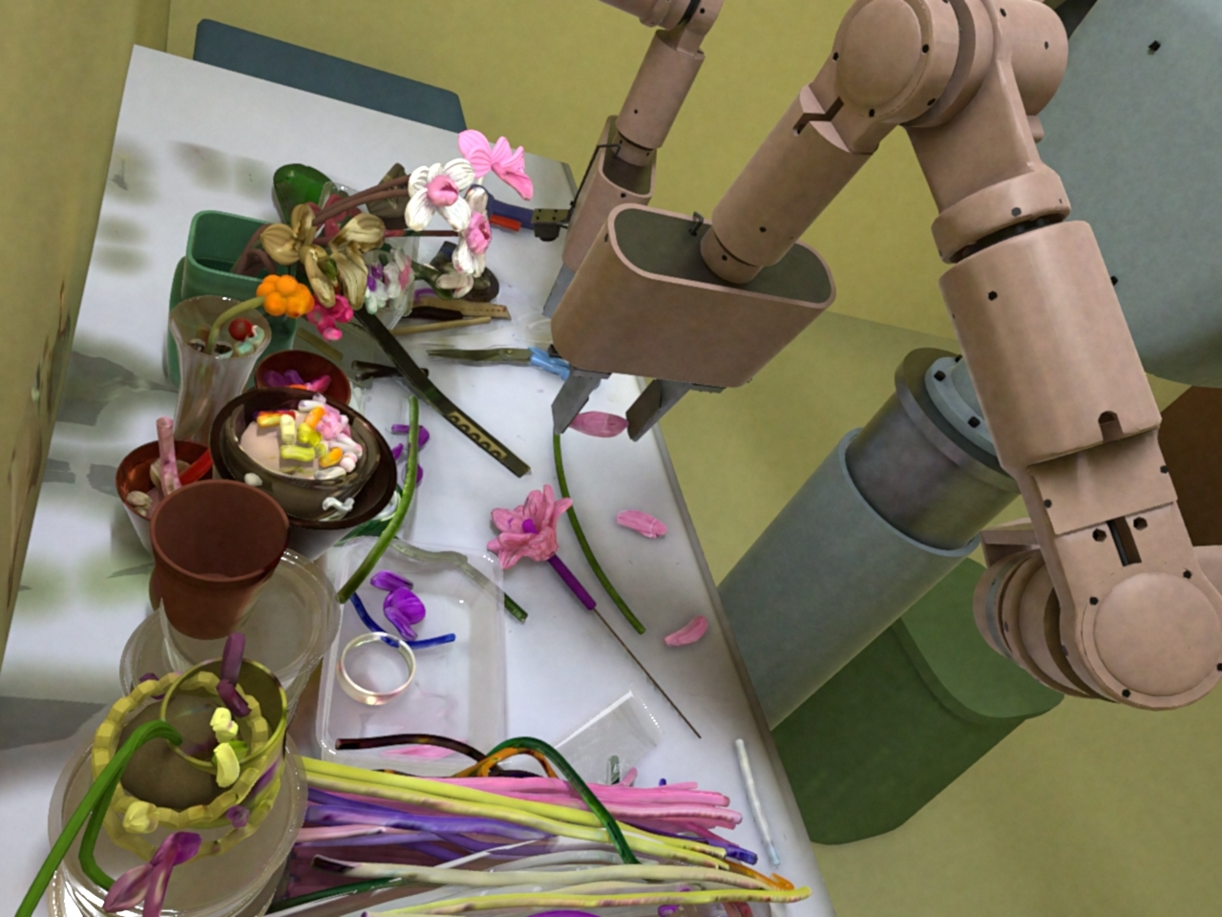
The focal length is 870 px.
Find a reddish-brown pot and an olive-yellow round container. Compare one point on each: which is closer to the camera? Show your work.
Reddish-brown pot: pixel (203, 553), depth ≈ 43.3 cm
Olive-yellow round container: pixel (182, 742), depth ≈ 32.9 cm
Compare the depths: 32.9 < 43.3
Closer to the camera: olive-yellow round container
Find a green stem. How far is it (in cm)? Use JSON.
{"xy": [633, 622], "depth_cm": 75.2}
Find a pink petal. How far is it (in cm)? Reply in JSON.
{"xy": [585, 422], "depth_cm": 64.4}
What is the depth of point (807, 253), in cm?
53.5
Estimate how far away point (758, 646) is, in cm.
101.1
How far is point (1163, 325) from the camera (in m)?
0.628
